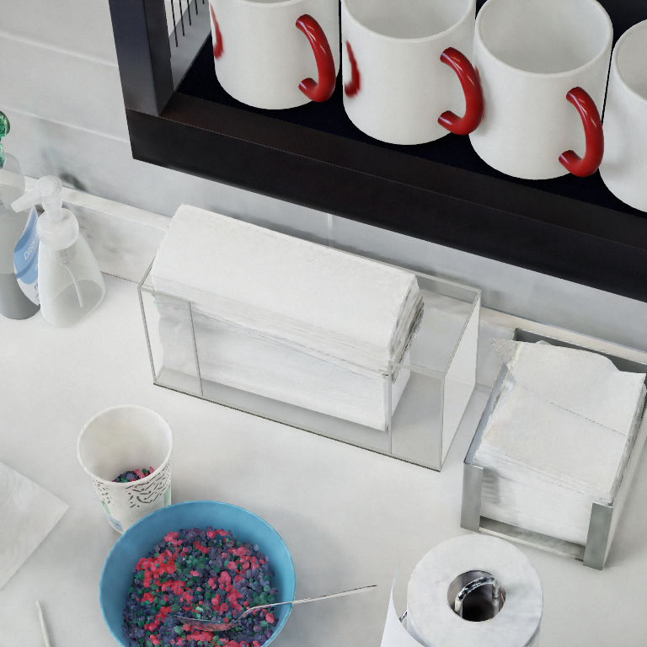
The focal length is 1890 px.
Q: Estimate the distance from the camera to the metal napkin holder at (593, 555).
A. 2.50 metres
B. 1.74 metres
A: B
Q: Estimate the distance that separates the folded paper towels at (210, 240) and the blue bowl at (142, 536).
A. 0.28 metres
B. 0.58 metres
A: A
Q: Give me the direct distance from the clear holder at (429, 382) to the patterned paper cup at (107, 437).
A. 2.06 metres
B. 1.09 metres
C. 0.58 metres
D. 0.31 metres
A: D
Q: camera to the blue bowl at (142, 536) distance pls
A. 0.90 metres
B. 1.73 metres
A: B
Q: Depth reading at the spot at pixel (262, 541)?
A. 1.20 metres
B. 0.83 metres
C. 1.73 metres
D. 2.50 metres
A: C
Q: The clear holder at (429, 382) is less than 0.95 metres from camera, true?
A. Yes
B. No
A: B
